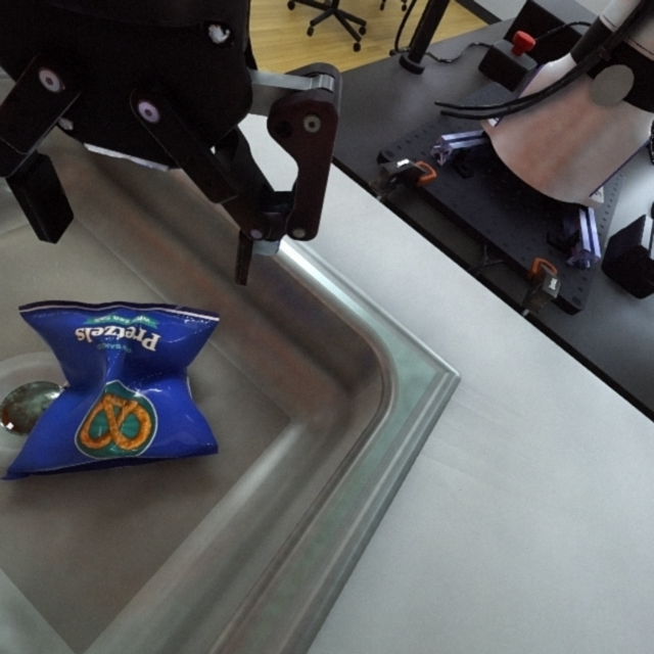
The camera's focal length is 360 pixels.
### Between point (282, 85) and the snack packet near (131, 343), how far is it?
Approx. 8.5 in

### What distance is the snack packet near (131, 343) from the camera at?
Approx. 10.3 in

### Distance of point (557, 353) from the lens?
Approx. 13.3 in

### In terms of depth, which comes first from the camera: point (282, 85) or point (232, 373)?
Point (282, 85)

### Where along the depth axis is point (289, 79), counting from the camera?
Approx. 4.6 in

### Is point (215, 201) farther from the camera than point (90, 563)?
No

